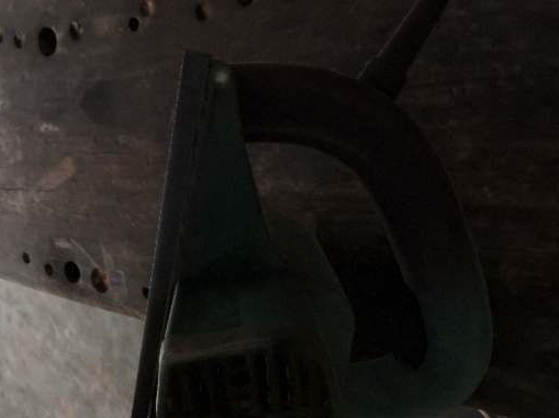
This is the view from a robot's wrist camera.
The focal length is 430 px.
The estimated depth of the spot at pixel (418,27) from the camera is 18 cm.
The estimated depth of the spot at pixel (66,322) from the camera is 138 cm.
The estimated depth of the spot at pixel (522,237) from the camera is 23 cm.
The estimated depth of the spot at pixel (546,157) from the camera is 22 cm.
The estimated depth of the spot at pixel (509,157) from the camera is 23 cm.
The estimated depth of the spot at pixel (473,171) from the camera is 23 cm.
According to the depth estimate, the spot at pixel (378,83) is 17 cm from the camera.
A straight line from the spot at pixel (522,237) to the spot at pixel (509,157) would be 4 cm long.
